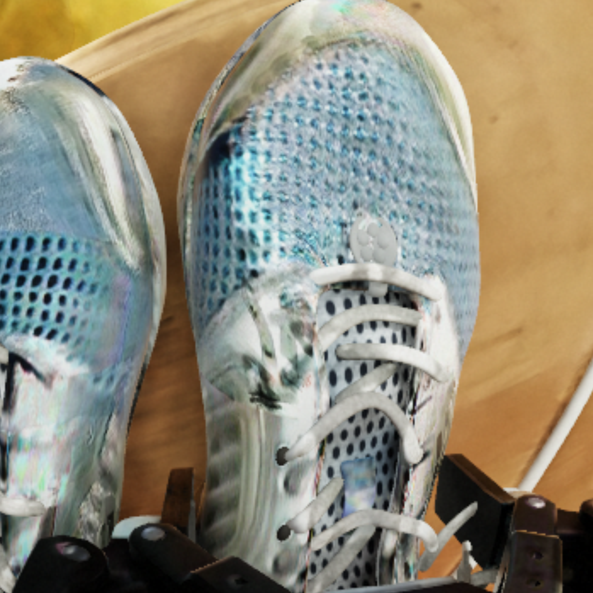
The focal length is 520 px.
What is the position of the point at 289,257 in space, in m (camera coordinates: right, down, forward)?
(-0.002, -0.009, 0.119)

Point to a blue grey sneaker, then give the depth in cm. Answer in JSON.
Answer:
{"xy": [333, 327], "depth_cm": 11.5}

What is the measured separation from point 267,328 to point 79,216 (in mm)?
55

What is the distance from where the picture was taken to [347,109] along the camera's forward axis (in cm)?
11.7

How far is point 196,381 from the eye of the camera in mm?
195

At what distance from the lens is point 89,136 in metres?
0.118

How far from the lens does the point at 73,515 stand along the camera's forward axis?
0.113m

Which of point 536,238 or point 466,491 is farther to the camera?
point 536,238

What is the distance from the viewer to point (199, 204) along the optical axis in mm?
131

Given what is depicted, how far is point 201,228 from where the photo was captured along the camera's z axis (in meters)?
0.129

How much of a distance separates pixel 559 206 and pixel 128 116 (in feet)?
0.561

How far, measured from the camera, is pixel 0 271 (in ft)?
0.374

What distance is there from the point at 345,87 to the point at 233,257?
4.9 cm

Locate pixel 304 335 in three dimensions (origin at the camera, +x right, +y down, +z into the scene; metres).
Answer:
(0.002, 0.009, 0.115)

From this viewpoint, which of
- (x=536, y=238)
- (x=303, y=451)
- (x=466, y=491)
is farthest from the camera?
(x=536, y=238)

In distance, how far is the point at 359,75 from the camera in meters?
0.114

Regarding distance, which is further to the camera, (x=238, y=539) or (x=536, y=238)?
(x=536, y=238)

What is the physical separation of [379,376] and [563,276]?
0.132 meters
